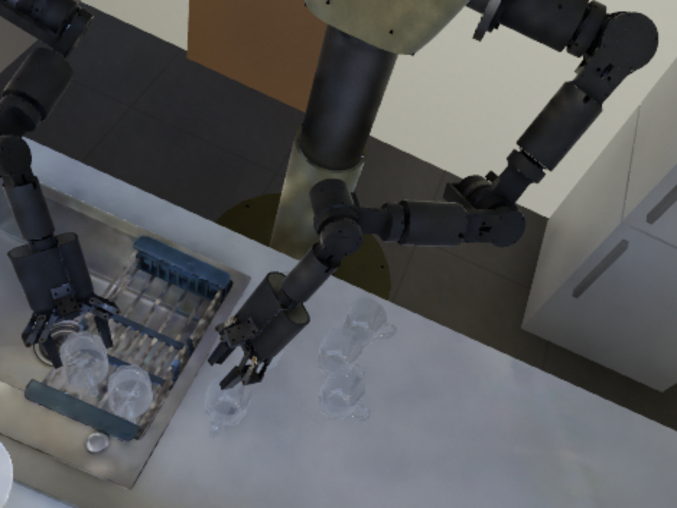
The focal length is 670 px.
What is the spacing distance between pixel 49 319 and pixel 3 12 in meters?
0.472

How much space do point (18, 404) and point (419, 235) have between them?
707mm

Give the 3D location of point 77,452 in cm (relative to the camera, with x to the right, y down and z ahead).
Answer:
(-41.5, 31.9, 110.1)

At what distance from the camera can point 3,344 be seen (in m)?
1.386

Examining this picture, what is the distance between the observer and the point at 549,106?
1.019m

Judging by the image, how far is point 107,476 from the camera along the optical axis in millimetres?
1089

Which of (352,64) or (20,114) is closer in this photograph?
(20,114)

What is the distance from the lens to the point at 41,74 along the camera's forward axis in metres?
1.045

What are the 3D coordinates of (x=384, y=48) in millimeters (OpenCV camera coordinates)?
(77, -333, 1108)

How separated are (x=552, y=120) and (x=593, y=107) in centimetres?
6.3

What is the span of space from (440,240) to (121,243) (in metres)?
0.701

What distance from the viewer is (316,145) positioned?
1.368 m

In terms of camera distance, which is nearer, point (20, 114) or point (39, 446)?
point (20, 114)

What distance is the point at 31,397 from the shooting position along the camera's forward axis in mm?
1132

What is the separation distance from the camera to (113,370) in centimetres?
140.0

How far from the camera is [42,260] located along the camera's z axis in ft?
3.392
